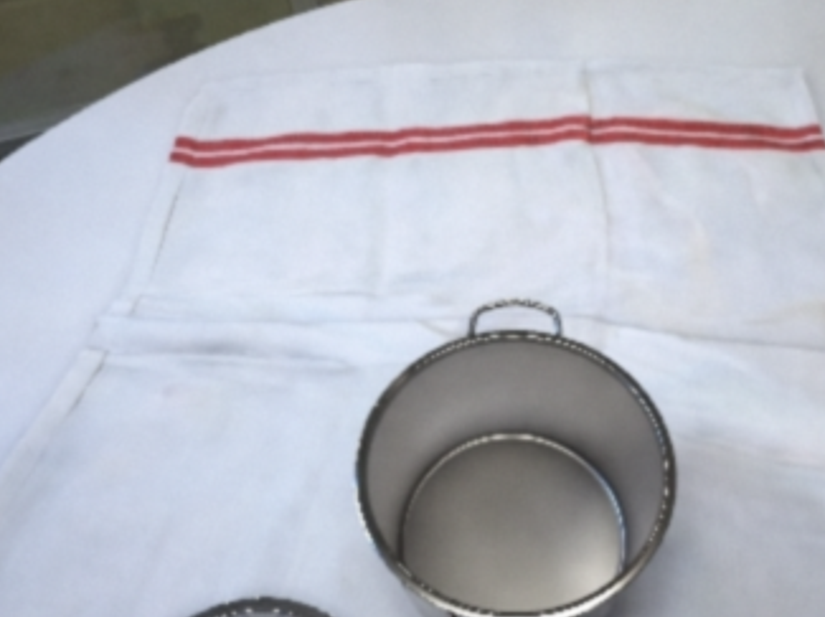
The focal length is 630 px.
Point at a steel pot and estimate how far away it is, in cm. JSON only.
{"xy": [486, 552], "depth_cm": 24.1}
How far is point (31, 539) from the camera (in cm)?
24.6
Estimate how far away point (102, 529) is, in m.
0.249
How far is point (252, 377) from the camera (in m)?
0.287
